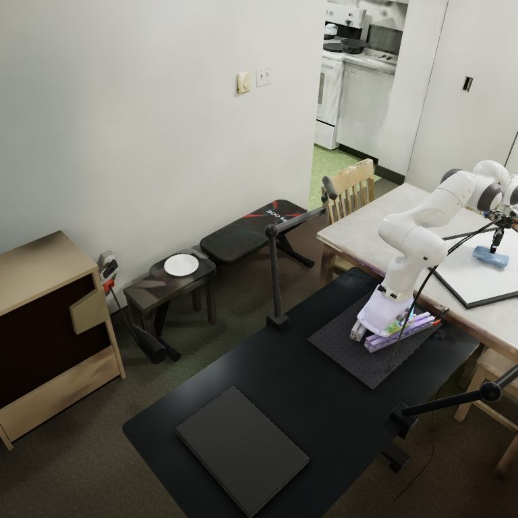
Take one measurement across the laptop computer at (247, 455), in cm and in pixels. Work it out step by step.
Physical size ≈ 35.0 cm
Edges: (202, 408), (280, 489)
Apparent size = √((280 - 202)² + (489 - 408)²) = 112 px
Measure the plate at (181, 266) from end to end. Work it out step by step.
Physical size ≈ 18.4 cm
Edges: (164, 265), (198, 265)
Apparent size = 198 - 164 = 34 px
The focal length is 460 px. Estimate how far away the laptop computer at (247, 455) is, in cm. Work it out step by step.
Depth = focal length · physical size / apparent size = 460 · 35.0 / 112 = 143.8 cm
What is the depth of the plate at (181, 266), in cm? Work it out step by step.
Depth = focal length · physical size / apparent size = 460 · 18.4 / 34 = 248.9 cm
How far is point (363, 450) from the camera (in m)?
1.411
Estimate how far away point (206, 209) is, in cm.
285.1
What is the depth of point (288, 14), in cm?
257.9
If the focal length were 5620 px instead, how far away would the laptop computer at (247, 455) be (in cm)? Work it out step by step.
Depth = focal length · physical size / apparent size = 5620 · 35.0 / 112 = 1756.2 cm
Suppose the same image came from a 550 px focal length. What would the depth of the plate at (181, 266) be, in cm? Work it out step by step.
Depth = focal length · physical size / apparent size = 550 · 18.4 / 34 = 297.6 cm
